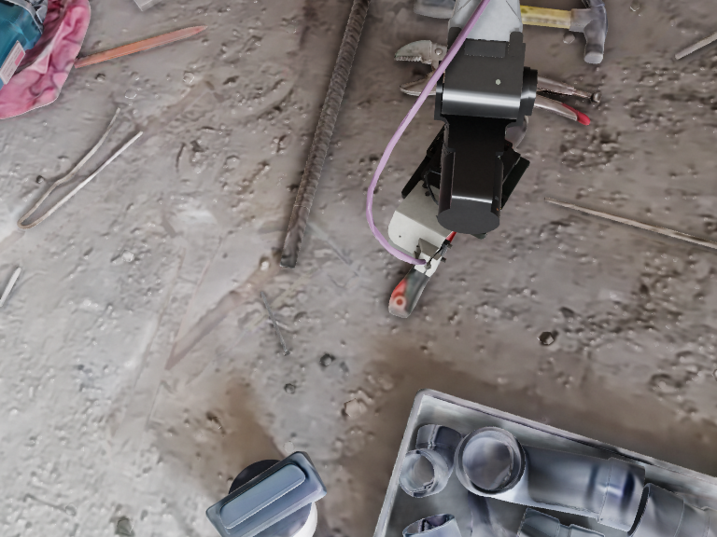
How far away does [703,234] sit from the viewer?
3.903 feet

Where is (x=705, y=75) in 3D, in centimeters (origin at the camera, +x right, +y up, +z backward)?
(39.9, 22.2, -126.1)

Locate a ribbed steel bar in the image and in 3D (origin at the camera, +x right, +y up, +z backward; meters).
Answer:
[320,154], at (-0.042, 0.127, -1.216)

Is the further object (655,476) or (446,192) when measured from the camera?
(655,476)

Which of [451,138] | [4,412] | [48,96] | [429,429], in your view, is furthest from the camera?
[48,96]

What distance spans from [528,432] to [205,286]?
1.245 feet

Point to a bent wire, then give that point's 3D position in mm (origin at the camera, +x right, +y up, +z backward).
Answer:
(91,151), at (-300, 132, -1234)

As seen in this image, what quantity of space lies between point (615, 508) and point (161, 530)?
442 millimetres

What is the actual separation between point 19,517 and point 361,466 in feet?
1.138

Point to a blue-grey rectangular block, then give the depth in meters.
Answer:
(290, 490), 0.980 meters

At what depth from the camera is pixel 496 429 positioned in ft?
3.354

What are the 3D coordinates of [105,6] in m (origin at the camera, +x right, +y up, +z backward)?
(-0.303, 0.315, -1.315)

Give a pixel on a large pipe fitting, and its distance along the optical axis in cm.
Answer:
(550,482), 101.7 cm

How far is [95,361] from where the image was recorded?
45.51 inches

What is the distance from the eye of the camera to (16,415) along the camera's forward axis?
1137 millimetres

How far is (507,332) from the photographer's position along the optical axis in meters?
1.153

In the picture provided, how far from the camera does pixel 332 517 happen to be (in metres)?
1.087

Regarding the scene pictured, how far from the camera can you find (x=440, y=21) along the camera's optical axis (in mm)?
1296

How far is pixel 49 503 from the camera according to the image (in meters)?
1.102

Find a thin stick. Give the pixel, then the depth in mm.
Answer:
(658, 230), 1184 mm

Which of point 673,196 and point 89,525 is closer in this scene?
point 89,525

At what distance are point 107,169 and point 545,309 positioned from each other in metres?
0.511
